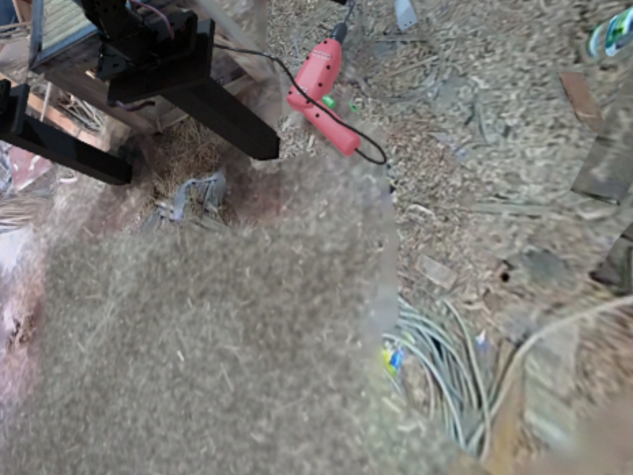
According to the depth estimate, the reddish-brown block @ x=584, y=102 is 0.771 metres from the camera.
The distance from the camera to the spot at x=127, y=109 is 0.720 metres.
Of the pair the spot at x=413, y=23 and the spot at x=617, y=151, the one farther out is the spot at x=413, y=23.
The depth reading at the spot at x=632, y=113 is 0.711 metres.
